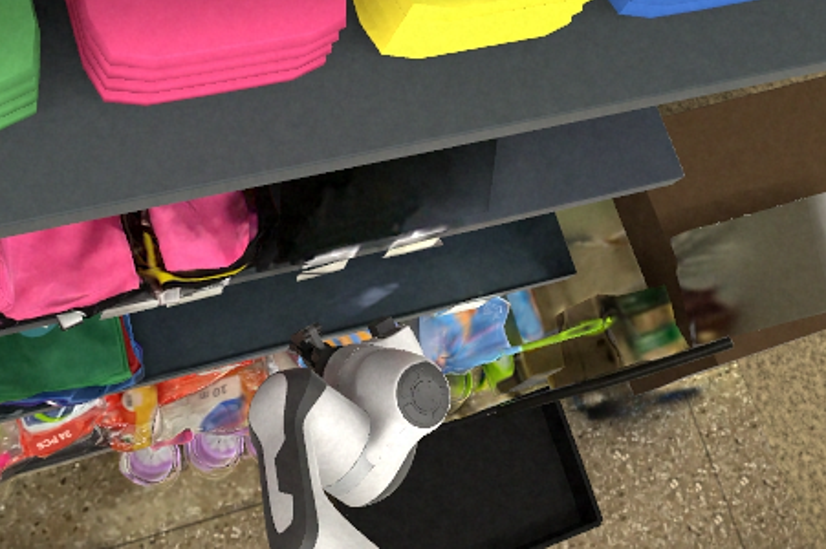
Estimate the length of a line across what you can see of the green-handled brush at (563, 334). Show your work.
Real size ≈ 18.9 cm
Endpoints: (504, 353), (602, 323)
Size in pixels = sqrt((602 - 504)^2 + (353 - 323)^2) = 102 px
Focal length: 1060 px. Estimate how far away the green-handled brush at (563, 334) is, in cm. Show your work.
Depth = focal length * real size / size in pixels = 1060 * 18.9 / 102 = 196.4 cm
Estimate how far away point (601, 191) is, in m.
1.467
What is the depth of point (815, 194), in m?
2.249
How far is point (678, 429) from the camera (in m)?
2.364
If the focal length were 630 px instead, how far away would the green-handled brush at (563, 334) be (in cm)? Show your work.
Depth = focal length * real size / size in pixels = 630 * 18.9 / 102 = 116.7 cm
